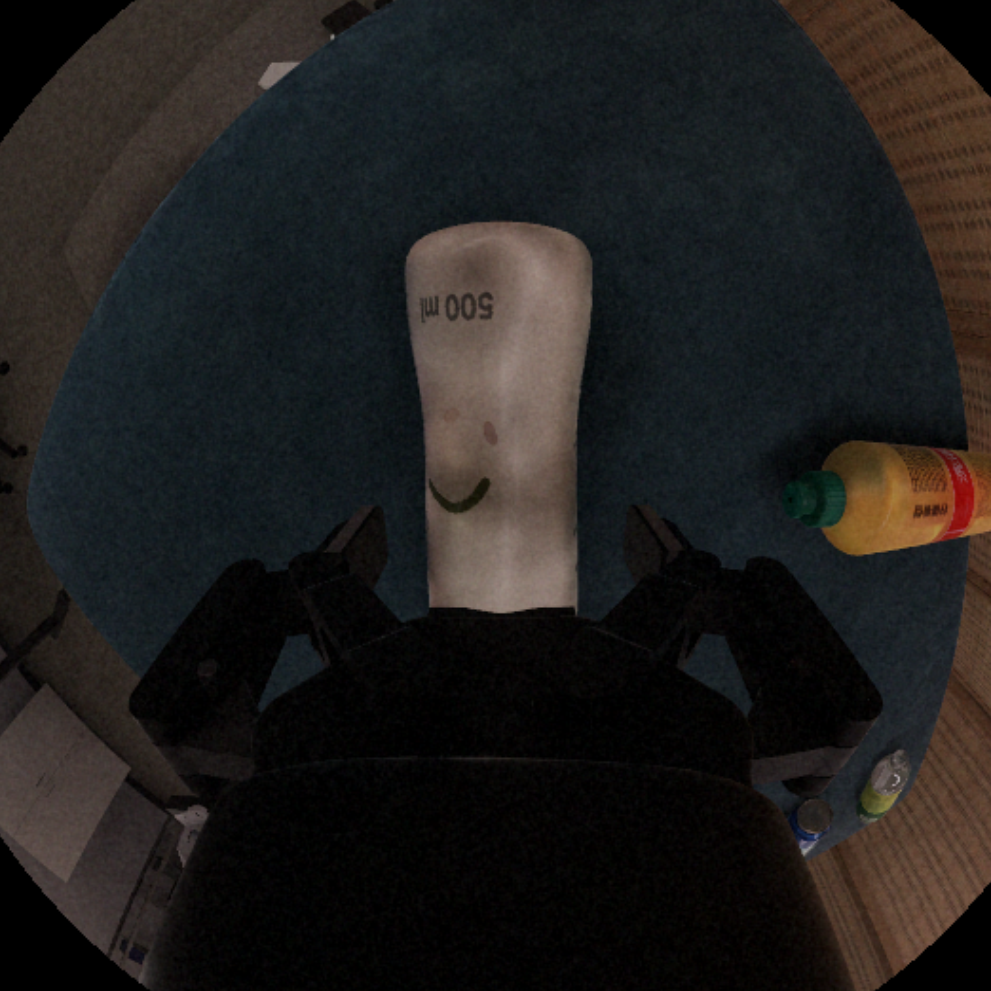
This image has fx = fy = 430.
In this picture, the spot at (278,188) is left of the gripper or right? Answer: Left, that's it.
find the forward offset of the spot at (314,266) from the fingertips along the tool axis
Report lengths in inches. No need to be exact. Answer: 2 inches forward.
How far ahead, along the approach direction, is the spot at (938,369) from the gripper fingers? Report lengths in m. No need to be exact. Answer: That'd be 0.05 meters.
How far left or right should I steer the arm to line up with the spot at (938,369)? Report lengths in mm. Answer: 285 millimeters to the right.
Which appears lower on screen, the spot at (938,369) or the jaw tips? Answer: The jaw tips are lower in the image.
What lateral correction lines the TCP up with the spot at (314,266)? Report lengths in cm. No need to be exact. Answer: 9 centimeters to the left.
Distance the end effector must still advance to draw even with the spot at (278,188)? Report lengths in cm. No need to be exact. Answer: 5 centimeters from the fingertips.
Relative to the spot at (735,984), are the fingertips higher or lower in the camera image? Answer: In the camera image, the fingertips appear higher than the spot at (735,984).
